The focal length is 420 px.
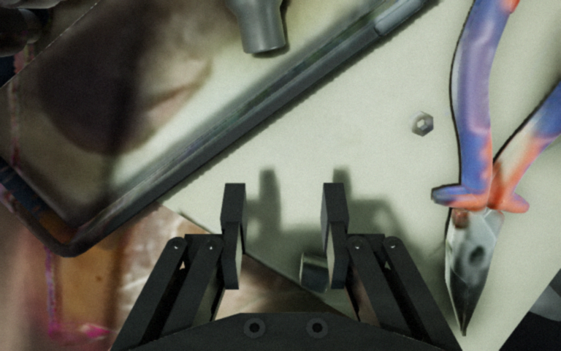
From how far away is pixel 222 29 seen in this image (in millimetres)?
160

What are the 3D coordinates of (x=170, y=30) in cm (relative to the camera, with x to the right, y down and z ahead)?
(-4.2, -5.6, 16.0)

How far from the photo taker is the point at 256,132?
0.637 feet

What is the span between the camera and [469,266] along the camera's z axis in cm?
20.3

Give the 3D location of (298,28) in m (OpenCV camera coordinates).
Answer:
(0.007, -0.056, 0.159)

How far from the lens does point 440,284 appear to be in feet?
0.73

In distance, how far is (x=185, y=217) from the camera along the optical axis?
0.21 meters

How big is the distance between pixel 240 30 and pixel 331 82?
0.179 ft

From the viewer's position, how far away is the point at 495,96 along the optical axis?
0.19 m

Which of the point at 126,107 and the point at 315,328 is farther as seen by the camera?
the point at 126,107

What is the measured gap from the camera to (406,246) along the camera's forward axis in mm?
215

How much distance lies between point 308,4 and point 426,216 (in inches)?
4.64

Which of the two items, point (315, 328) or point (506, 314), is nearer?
point (315, 328)

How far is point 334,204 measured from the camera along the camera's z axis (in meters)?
0.14

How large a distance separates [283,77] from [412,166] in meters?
0.08

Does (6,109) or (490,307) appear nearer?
(6,109)

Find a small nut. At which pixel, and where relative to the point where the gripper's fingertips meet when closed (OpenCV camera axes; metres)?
(413,121), offset (0.058, -0.033, 0.037)

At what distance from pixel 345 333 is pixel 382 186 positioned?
0.12 m
